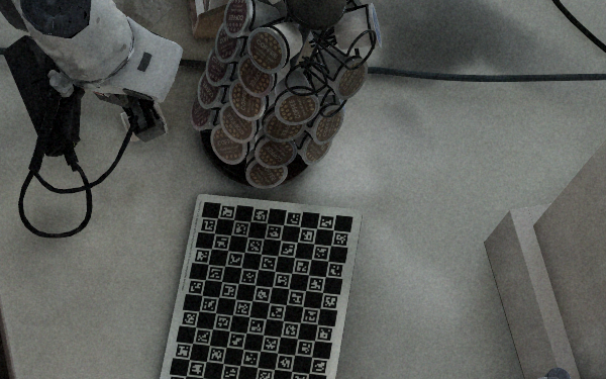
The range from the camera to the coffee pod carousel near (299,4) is 1.93 metres.
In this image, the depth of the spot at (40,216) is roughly 2.14 metres.
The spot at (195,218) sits 2.17 metres from the camera.
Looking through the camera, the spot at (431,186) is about 2.26 metres away.
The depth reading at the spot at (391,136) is 2.28 metres.
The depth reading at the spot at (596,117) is 2.35 metres.
